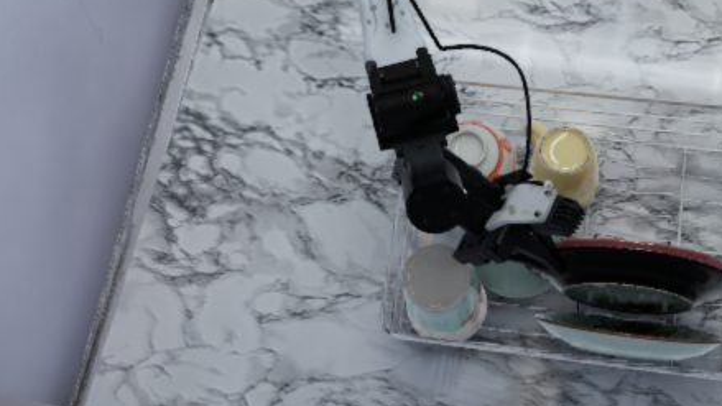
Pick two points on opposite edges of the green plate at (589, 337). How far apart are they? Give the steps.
True size ≈ 17.0 cm
Edge pixels: (544, 327), (711, 348)
Size in pixels = √((711 − 544)² + (348 − 327)²) = 168 px
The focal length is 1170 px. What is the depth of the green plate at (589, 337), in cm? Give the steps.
Distance from the camera = focal length × true size / size in pixels = 1170 × 17.0 / 168 = 118.4 cm
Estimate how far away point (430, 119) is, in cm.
113.7
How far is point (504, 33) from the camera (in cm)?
151.6
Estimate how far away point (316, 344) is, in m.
1.39
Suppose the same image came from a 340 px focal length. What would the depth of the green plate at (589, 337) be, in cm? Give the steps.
Distance from the camera = focal length × true size / size in pixels = 340 × 17.0 / 168 = 34.4 cm
